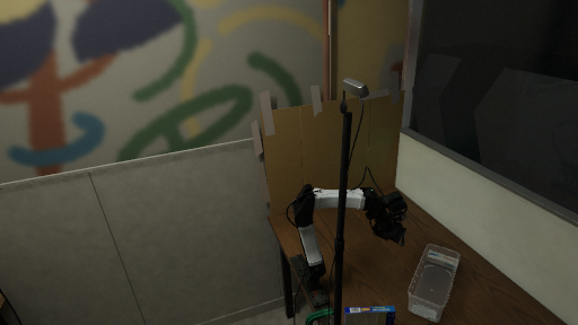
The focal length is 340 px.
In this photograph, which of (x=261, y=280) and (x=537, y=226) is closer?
(x=537, y=226)

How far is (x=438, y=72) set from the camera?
157.7 centimetres

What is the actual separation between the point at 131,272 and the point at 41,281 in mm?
389

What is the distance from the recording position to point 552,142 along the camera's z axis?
114.4 centimetres

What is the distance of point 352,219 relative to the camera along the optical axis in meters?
1.790

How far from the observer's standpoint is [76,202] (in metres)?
1.497

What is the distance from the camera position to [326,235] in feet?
5.537

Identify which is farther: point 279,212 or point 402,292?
point 279,212

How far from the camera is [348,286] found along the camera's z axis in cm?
139.3

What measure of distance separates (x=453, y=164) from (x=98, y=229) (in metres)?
1.682

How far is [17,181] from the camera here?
1.383m

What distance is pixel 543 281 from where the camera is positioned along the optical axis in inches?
48.80

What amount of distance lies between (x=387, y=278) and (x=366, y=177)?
667mm

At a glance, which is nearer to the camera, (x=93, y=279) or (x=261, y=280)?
(x=93, y=279)

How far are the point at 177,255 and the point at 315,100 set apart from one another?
3.548ft

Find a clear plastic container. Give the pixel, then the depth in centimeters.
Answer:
(422,293), 133.3 centimeters

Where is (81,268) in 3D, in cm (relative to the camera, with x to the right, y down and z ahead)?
(-100.7, 51.3, 163.6)

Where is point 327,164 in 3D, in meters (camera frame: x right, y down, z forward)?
(0.211, 0.009, 1.826)
